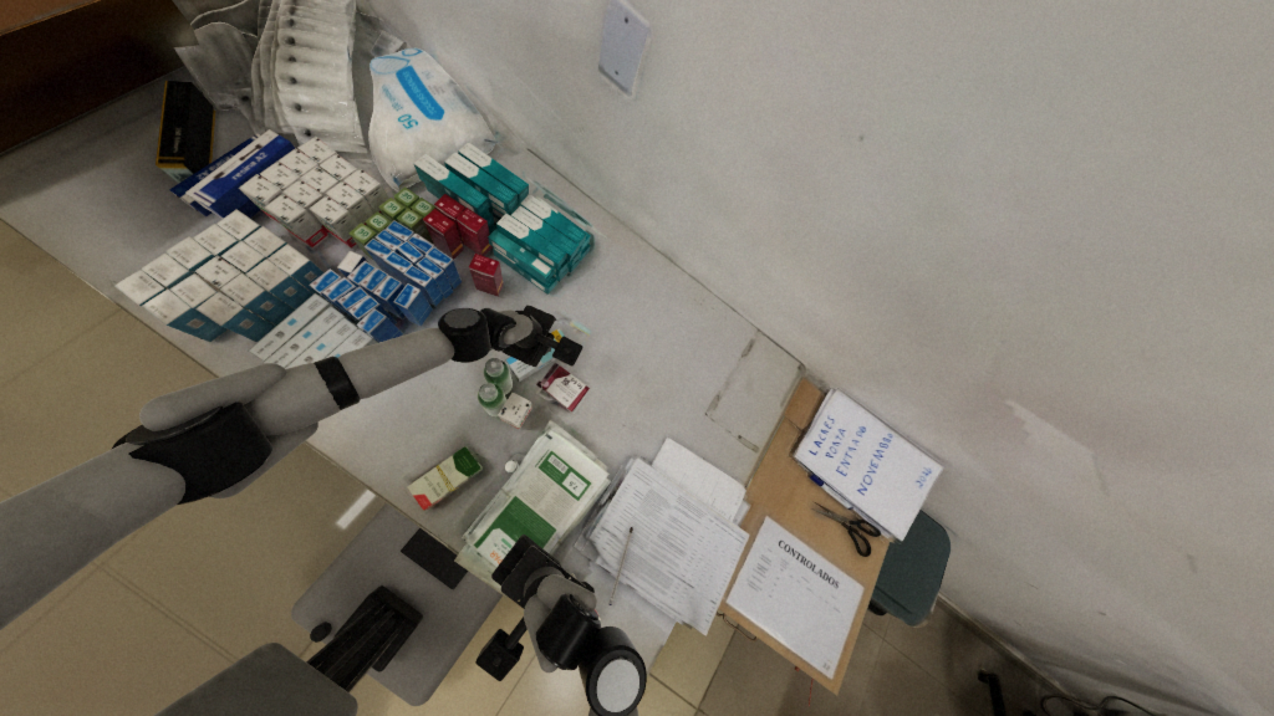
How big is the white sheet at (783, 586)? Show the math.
True span ≈ 29.7 cm
Edge pixels: (746, 558), (848, 634)
Span in pixels = √((848 − 746)² + (634 − 558)²) = 127 px
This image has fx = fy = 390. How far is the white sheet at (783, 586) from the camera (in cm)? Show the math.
Distance = focal length × true span / span in pixels = 390 × 29.7 / 127 = 91.2 cm
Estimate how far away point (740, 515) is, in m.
0.85
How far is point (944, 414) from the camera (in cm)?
87.0
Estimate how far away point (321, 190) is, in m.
0.74
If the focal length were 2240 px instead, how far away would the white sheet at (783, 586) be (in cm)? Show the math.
Distance = focal length × true span / span in pixels = 2240 × 29.7 / 127 = 523.8 cm
